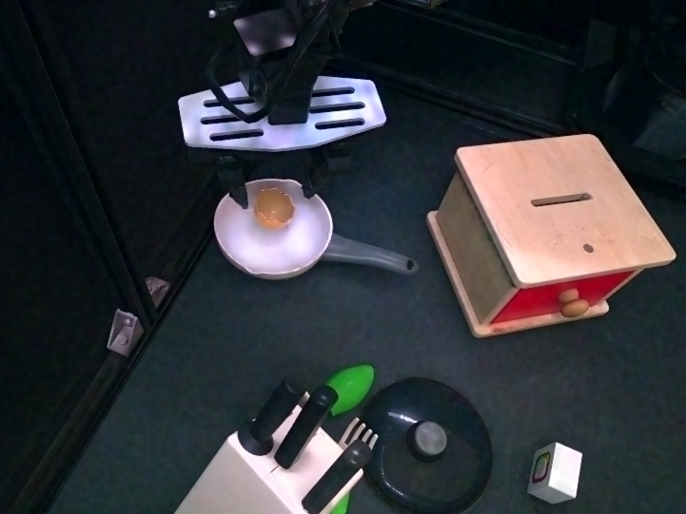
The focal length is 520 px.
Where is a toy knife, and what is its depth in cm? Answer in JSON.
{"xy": [349, 459], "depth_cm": 26.4}
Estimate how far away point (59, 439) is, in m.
0.41
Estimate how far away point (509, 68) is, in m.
0.73
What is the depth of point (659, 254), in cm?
43.5
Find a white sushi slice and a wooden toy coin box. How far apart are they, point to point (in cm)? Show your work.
White sushi slice: at (552, 483), depth ≈ 40.2 cm
Wooden toy coin box: at (506, 272), depth ≈ 43.8 cm
Gap across the image ≈ 16.5 cm
Depth gap = 43.8 − 40.2 = 3.6 cm
Total distance = √(gap across the image² + depth gap²) = √(16.5² + 3.6²) = 16.9 cm
